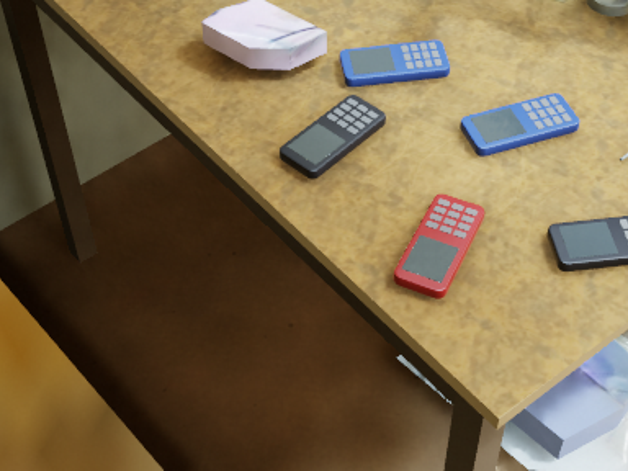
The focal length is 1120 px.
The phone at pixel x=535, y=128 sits 1108 mm from the camera.
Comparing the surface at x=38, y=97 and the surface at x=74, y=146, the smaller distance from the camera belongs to the surface at x=38, y=97.
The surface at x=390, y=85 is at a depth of 1172 mm.
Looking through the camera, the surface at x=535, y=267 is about 1010 mm away.
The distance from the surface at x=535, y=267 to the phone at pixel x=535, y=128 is 167 mm.
